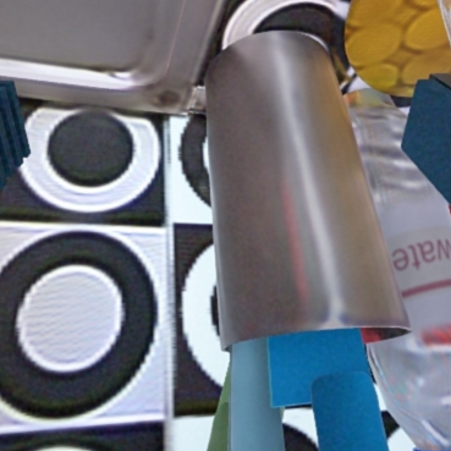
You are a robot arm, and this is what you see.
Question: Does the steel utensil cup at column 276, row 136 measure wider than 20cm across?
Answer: no

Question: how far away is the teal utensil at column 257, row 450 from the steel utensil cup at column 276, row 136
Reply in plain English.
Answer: Around 12.8cm.

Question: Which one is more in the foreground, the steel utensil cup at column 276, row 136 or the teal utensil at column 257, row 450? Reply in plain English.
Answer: Closer: the teal utensil

